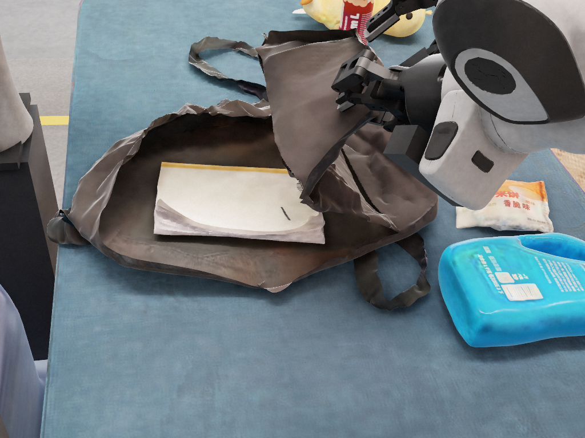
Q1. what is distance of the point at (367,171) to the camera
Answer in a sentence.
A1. From where the picture was taken, the point at (367,171) is about 92.4 centimeters away.

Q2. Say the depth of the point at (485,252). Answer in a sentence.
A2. The camera is separated from the point at (485,252) by 76.0 centimeters.

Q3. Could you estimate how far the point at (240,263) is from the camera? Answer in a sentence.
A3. The point at (240,263) has a depth from the camera of 78.8 centimeters.

